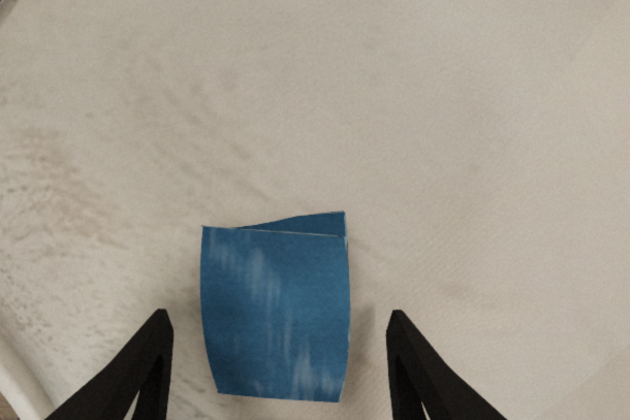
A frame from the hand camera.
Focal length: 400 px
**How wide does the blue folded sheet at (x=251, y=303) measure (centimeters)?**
5.4 centimeters

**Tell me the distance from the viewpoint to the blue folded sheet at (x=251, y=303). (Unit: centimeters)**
14.0 centimeters

